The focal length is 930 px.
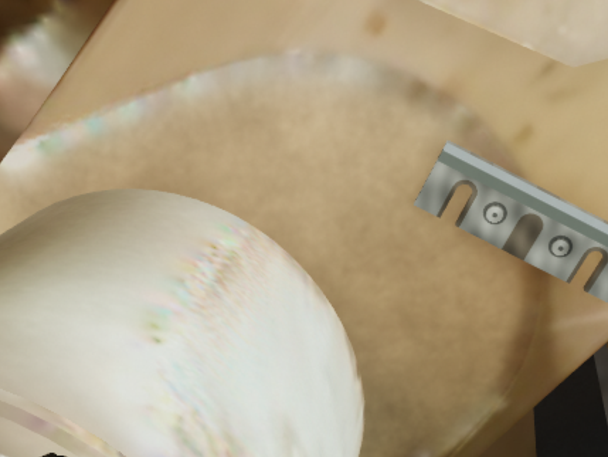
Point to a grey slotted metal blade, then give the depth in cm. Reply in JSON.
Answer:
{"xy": [512, 210], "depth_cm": 34.5}

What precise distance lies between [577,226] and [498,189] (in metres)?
0.033

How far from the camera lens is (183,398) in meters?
0.259

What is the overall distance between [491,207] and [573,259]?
38 millimetres

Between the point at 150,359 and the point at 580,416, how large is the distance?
0.444m

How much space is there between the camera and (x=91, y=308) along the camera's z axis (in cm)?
27.7

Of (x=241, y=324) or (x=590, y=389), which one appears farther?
(x=590, y=389)

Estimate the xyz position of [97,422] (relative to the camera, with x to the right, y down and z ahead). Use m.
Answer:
(-0.051, 0.048, 0.232)

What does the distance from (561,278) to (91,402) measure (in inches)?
7.52

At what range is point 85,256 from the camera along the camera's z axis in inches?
12.15

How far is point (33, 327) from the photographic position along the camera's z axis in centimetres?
26.0

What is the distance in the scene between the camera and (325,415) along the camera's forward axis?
32.3cm

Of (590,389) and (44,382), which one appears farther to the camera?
(590,389)

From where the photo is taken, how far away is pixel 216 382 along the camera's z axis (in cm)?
27.4

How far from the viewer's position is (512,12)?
0.289 metres

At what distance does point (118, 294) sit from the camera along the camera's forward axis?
289 millimetres

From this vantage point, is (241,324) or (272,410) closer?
(272,410)

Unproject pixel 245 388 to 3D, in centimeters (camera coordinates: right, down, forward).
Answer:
(-1.8, 4.8, 28.2)
